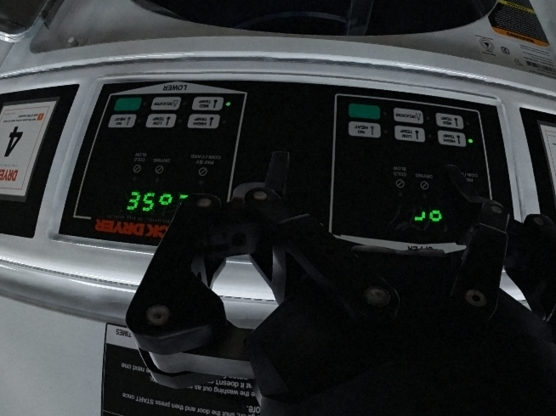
From fingertips to the spot at pixel (x=552, y=203), what's the distance (millimeters)?
180 millimetres

From fingertips to the spot at pixel (x=409, y=188), what's the distance (millimeters)?
74 millimetres

